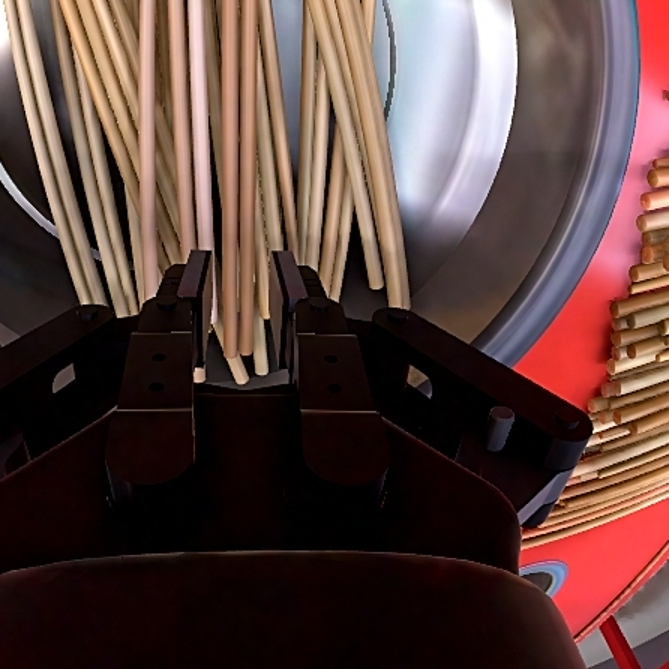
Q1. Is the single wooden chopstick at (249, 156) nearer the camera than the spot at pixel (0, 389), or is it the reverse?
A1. The spot at pixel (0, 389)

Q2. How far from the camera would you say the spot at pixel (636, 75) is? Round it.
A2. Approx. 6 inches

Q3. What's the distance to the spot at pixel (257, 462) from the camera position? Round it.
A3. Approx. 3 inches

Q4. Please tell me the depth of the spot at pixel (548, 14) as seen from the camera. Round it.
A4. Approx. 7 inches

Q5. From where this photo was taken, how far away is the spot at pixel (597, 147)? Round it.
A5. Approx. 7 inches

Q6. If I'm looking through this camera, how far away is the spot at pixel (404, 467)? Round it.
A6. Approx. 3 inches

